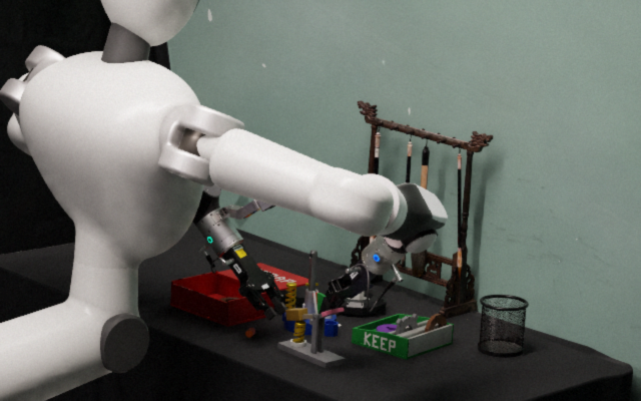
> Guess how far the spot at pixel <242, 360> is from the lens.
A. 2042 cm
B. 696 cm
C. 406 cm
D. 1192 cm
C. 406 cm
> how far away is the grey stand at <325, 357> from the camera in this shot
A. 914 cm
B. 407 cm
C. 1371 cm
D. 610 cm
B. 407 cm
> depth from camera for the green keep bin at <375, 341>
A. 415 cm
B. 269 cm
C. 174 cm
A. 415 cm
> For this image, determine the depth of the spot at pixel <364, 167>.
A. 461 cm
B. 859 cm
A. 461 cm
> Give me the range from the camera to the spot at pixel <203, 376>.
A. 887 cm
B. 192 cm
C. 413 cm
C. 413 cm
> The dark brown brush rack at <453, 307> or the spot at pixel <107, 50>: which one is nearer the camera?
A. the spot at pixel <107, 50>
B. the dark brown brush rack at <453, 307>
A. the spot at pixel <107, 50>
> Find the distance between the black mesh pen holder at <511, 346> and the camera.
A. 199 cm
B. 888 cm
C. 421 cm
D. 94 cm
C. 421 cm
